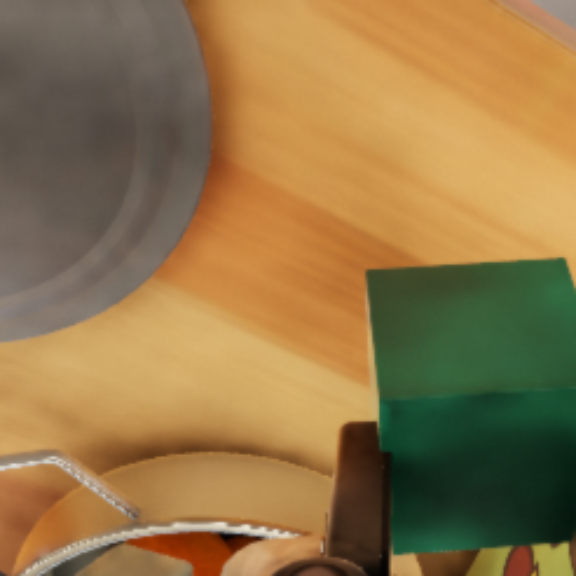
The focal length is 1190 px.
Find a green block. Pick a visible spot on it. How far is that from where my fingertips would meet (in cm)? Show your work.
Where the fingertips would meet: at (483, 474), depth ≈ 16.8 cm
Green block: at (485, 373), depth ≈ 15.2 cm
Ahead = object depth − fingertip depth = 15.2 − 16.8 = -1.6 cm
Right of the fingertips ≈ -0.1 cm
Down from the fingertips ≈ -1.4 cm
Total distance = √(ahead² + right² + down²) = √((-1.6)² + (-0.1)² + (-1.4)²) = 2.1 cm
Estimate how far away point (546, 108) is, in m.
0.20
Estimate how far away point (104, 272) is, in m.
0.21
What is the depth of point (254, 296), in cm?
22.1
